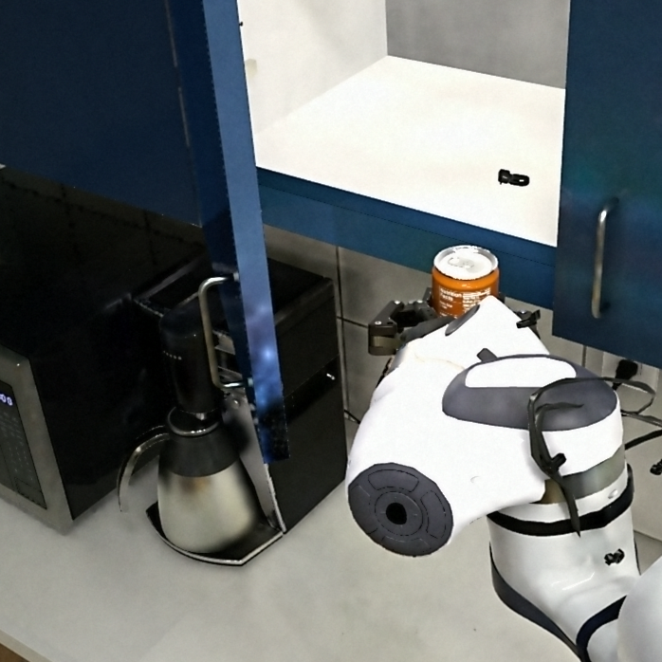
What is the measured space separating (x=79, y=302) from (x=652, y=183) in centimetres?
94.3

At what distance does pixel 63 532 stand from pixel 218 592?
28.2 cm

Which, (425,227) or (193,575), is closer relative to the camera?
(425,227)

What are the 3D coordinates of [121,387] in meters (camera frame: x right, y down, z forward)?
(-0.309, 0.084, 1.682)

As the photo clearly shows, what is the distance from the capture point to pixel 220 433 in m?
1.577

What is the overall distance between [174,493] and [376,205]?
632 millimetres

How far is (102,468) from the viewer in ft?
5.585

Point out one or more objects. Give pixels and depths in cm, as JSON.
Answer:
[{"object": "blue cabinet door", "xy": [236, 259], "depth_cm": 82.0}]

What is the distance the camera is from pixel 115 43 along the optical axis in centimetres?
121.4

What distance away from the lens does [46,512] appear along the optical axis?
1.678 metres

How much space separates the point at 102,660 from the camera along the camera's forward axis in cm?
149.7

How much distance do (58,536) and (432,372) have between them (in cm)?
106.8

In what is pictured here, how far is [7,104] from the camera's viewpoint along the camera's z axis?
138.4 cm

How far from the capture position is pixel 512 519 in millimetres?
726

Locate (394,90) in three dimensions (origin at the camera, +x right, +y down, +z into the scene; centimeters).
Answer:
(7.5, -28.7, 136.7)

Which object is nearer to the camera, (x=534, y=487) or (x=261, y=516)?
(x=534, y=487)

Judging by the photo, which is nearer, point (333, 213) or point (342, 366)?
point (333, 213)

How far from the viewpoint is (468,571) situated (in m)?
1.586
